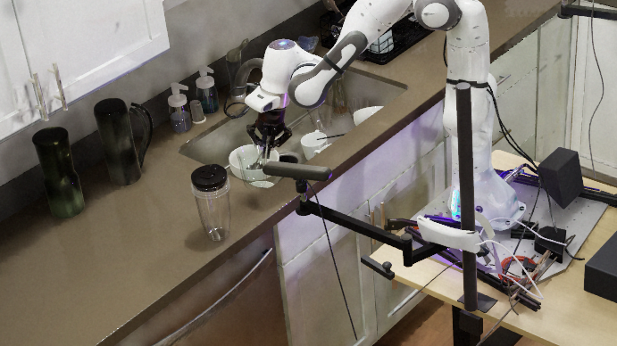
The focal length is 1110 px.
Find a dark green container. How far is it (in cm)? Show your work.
Position in the image: (55, 163)
Opposite edges: (47, 127), (71, 217)
Size in pixels = sqrt((71 - 47)^2 + (217 - 127)^2) = 93 px
True size: about 27.0 cm
Distance = focal length * true size / size in pixels = 1110 * 27.0 / 93 = 322.3 cm
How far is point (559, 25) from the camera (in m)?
4.187
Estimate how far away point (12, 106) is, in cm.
270.8
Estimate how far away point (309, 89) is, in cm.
286.2
